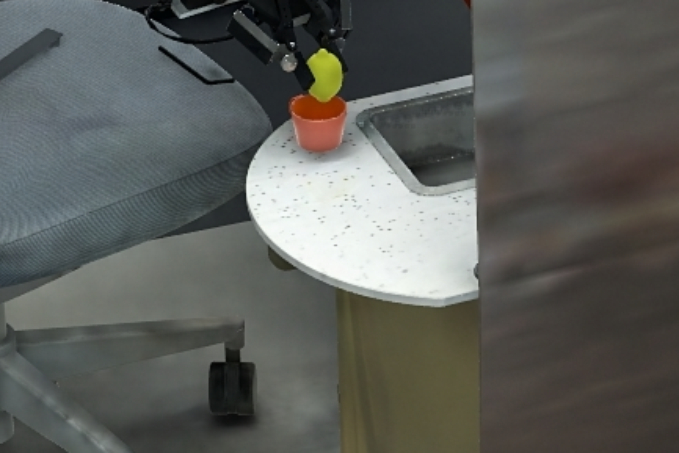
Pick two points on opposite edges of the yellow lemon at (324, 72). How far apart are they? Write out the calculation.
Actual size: about 5.7 cm
Opposite edges: (324, 48), (324, 101)
Apparent size = 101 - 48 = 53 px
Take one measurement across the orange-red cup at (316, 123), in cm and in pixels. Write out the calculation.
Actual size: about 5.2 cm
Opposite edges: (293, 123), (344, 123)
Apparent size = 344 - 293 = 51 px
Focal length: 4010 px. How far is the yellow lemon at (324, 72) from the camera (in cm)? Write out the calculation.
Distance from the camera = focal length * actual size / apparent size = 4010 * 5.7 / 53 = 431.3 cm
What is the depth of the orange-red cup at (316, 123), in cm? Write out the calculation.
Distance from the camera = focal length * actual size / apparent size = 4010 * 5.2 / 51 = 408.9 cm
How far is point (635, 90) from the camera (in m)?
3.824
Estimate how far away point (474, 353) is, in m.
3.932
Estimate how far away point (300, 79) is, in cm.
408.7
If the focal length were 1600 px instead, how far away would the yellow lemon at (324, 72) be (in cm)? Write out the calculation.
Distance from the camera = focal length * actual size / apparent size = 1600 * 5.7 / 53 = 172.1 cm
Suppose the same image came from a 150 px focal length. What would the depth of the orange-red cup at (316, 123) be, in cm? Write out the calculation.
Distance from the camera = focal length * actual size / apparent size = 150 * 5.2 / 51 = 15.3 cm
